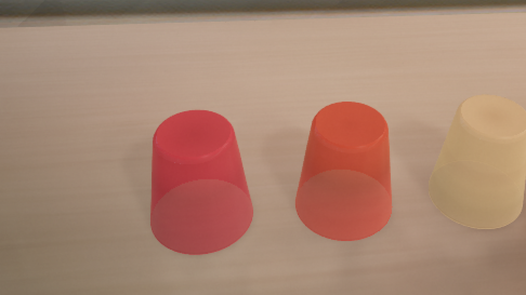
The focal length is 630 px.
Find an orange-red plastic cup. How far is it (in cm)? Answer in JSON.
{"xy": [329, 197], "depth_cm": 45.8}
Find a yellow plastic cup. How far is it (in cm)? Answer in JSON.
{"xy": [495, 142], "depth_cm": 45.4}
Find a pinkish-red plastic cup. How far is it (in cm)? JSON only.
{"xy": [194, 175], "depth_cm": 42.4}
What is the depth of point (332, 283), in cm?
44.4
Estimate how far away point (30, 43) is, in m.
0.666
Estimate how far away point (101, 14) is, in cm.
73.4
